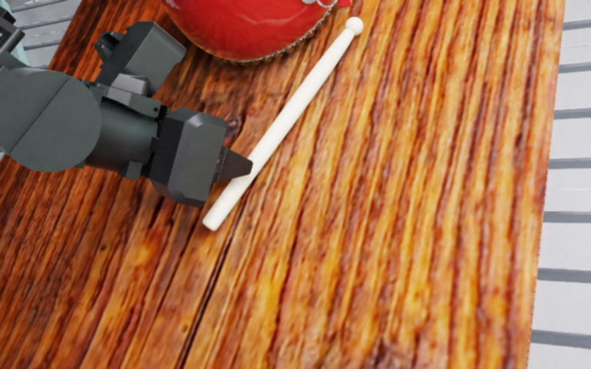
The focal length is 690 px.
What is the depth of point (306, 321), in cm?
48.7
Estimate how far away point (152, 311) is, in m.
0.561
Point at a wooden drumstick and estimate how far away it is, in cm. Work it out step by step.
Location: (262, 149)
Edges: (207, 227), (359, 18)
Span in pixels = sqrt((359 - 207)**2 + (227 - 18)**2) = 258 px
Real span ~ 22.4 cm
Distance from the camera = focal length * real span / span in pixels = 690 * 22.4 / 258 = 59.9 cm
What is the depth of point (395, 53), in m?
0.579
